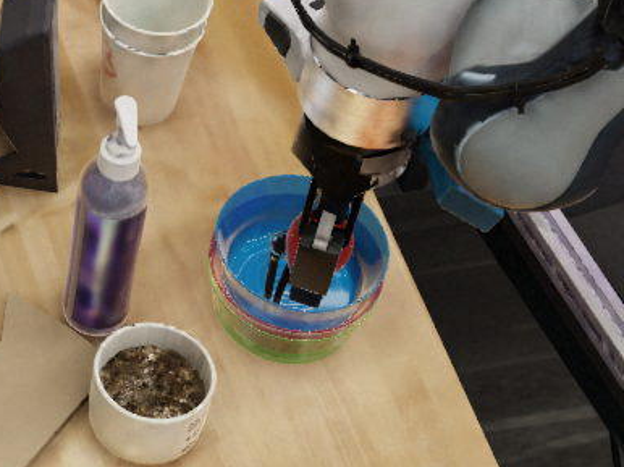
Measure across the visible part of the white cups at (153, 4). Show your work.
True size ≈ 8.1 cm
Opposite edges: (105, 4), (212, 4)
Size in the image = 212 − 105 = 107 px
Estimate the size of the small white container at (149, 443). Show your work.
True size ≈ 9.3 cm
Opposite edges: (128, 460), (169, 325)
Size in the image = √((169 − 128)² + (460 − 325)²) = 141 px
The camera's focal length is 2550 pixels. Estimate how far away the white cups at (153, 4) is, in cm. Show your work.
Distance = focal length × true size ÷ size in the image = 2550 × 8.1 ÷ 107 = 193.0 cm
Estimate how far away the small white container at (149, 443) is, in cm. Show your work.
Distance = focal length × true size ÷ size in the image = 2550 × 9.3 ÷ 141 = 168.2 cm
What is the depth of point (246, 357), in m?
1.746
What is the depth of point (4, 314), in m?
1.743
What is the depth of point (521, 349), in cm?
300.2
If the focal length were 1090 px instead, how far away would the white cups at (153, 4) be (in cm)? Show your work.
Distance = focal length × true size ÷ size in the image = 1090 × 8.1 ÷ 107 = 82.5 cm
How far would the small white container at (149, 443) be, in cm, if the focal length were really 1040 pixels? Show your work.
Distance = focal length × true size ÷ size in the image = 1040 × 9.3 ÷ 141 = 68.6 cm
